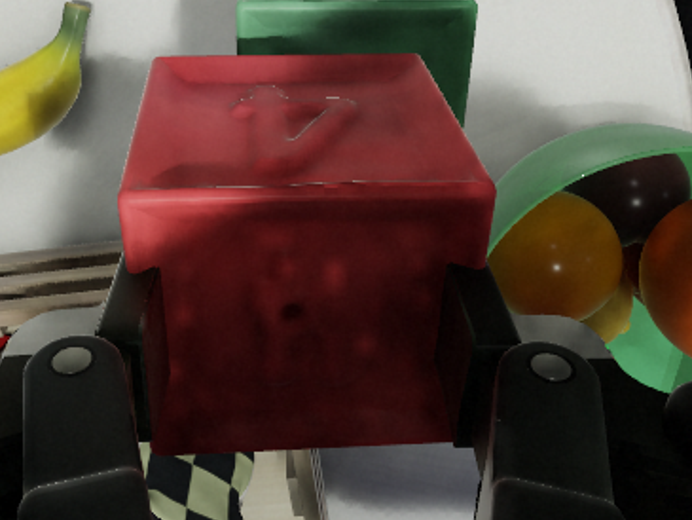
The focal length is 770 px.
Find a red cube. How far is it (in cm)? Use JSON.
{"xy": [325, 253], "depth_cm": 11.5}
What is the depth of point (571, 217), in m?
0.297
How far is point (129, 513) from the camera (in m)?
0.069
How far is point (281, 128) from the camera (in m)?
0.127
